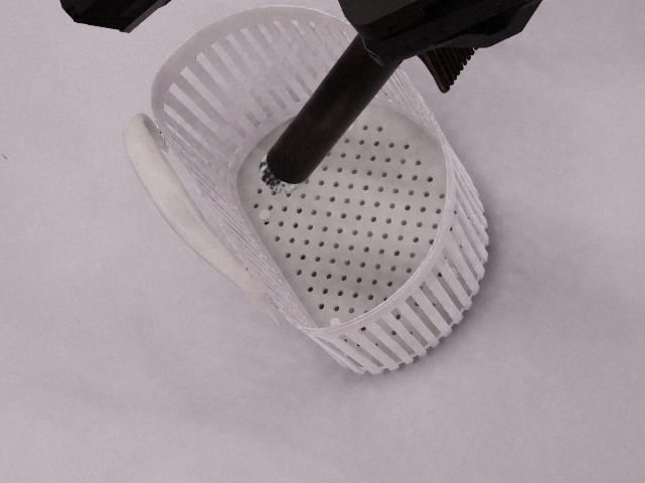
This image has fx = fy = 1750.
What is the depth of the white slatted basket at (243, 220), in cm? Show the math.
Actual span ≈ 15.9 cm
Edges: (175, 50), (465, 309)
Span in the image = sqrt((465 - 175)^2 + (309 - 50)^2) = 389 px
Distance from the camera = focal length * actual span / span in the image = 1750 * 15.9 / 389 = 71.5 cm
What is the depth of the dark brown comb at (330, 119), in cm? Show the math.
Actual span ≈ 1.8 cm
Edges: (307, 101), (345, 131)
Span in the image = sqrt((345 - 307)^2 + (131 - 101)^2) = 48 px
Distance from the camera = focal length * actual span / span in the image = 1750 * 1.8 / 48 = 65.6 cm
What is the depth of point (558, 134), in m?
0.728
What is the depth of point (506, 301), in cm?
71.3
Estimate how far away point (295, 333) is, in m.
0.737
